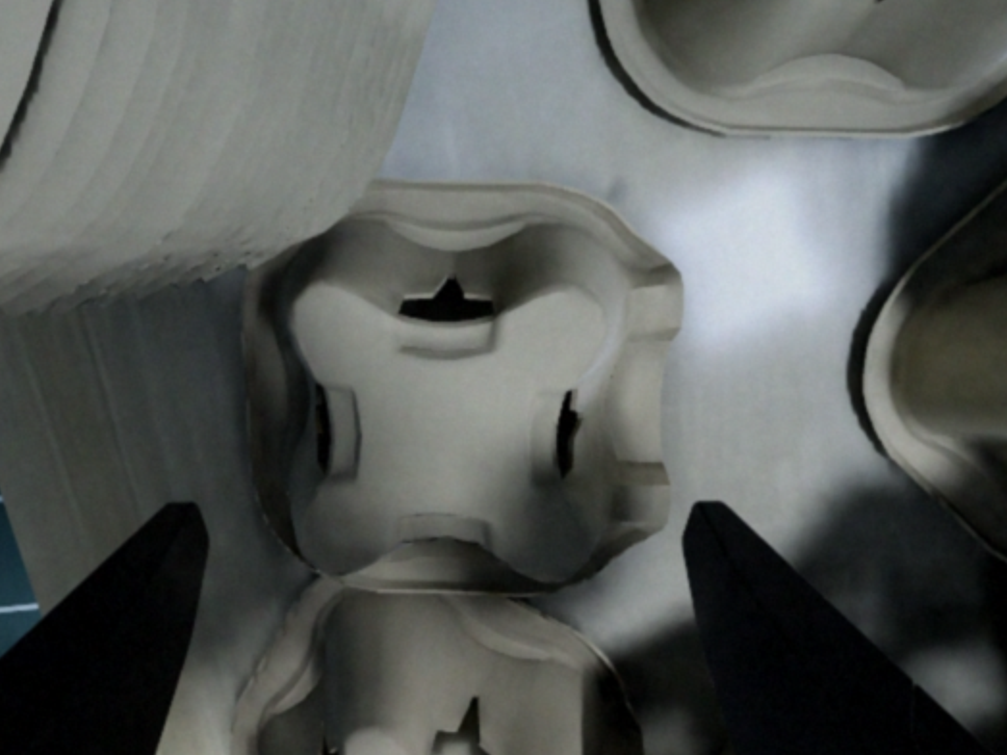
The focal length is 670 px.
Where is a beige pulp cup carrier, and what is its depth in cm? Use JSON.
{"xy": [484, 490], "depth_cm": 13.3}
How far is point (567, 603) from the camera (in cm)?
19.4
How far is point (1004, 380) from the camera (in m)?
0.144
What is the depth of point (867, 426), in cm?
17.7
